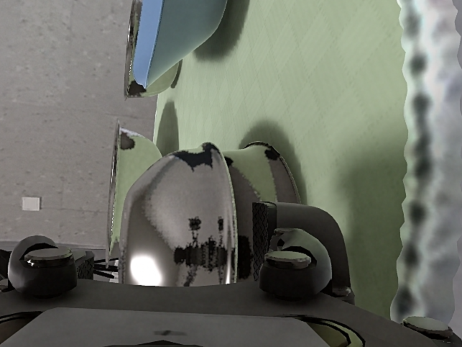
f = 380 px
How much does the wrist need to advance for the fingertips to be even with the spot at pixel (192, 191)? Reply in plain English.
Depth-wise, along the approach, the spot at pixel (192, 191) lies in front of the fingers by 3.4 centimetres.
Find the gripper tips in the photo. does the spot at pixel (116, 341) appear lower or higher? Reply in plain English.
In the photo, the spot at pixel (116, 341) appears lower than the gripper tips.
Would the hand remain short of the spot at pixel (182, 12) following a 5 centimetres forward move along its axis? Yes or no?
Yes
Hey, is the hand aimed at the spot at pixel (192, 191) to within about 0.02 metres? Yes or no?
No
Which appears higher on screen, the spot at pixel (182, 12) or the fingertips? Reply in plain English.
In the image, the spot at pixel (182, 12) appears higher than the fingertips.
